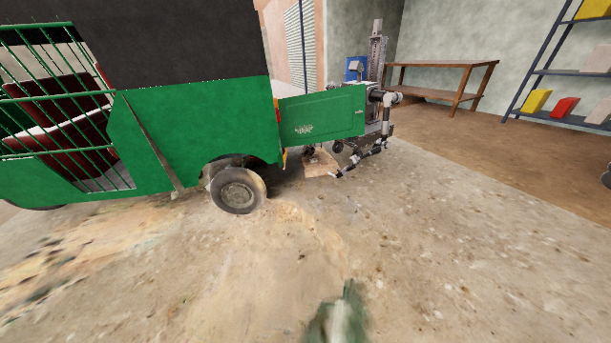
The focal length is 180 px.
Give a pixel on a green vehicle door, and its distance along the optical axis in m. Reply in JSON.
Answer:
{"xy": [327, 108], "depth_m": 1.417}

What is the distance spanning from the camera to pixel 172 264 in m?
1.24

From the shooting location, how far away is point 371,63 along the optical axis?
1767mm

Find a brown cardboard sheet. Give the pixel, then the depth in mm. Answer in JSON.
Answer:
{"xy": [314, 165], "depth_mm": 2039}

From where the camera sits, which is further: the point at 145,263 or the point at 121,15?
the point at 145,263

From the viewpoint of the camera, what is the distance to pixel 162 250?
1.34m

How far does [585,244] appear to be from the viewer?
107.5 cm

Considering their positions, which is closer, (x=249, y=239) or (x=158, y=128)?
(x=158, y=128)

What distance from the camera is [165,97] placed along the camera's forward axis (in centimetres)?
102.2

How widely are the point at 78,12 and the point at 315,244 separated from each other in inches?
66.39

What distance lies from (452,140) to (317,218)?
2.20 meters

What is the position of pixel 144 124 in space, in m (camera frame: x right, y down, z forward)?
(-0.976, -0.287, 1.075)

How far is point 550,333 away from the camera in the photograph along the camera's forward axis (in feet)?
2.52

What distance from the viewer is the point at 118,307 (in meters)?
1.04

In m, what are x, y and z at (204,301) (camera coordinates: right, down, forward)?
(-0.584, 0.756, 1.028)

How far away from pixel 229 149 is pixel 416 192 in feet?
5.22

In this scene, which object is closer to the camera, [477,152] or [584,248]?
[584,248]

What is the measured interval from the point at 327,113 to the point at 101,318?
1.91m

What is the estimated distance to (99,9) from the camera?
786mm
